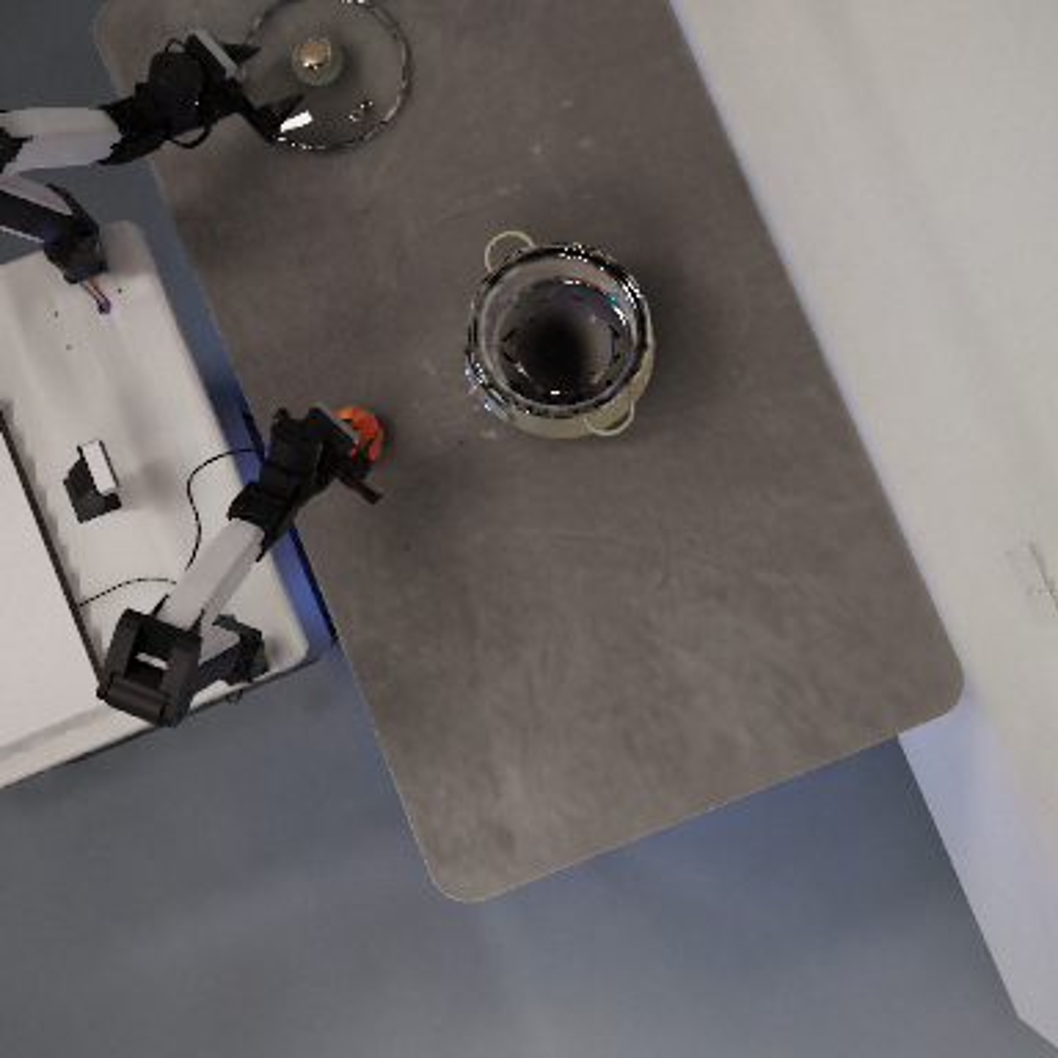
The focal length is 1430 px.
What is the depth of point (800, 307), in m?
2.02
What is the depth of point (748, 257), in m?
2.03
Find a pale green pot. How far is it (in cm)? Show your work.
Pixel: (538, 304)
Edge pixels: (541, 434), (579, 245)
Apparent span = √((579 − 541)² + (434 − 245)²) = 193 px
Actual span ≈ 25.5 cm
Depth = focal length × actual span / apparent span = 1430 × 25.5 / 193 = 188.9 cm
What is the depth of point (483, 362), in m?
1.86
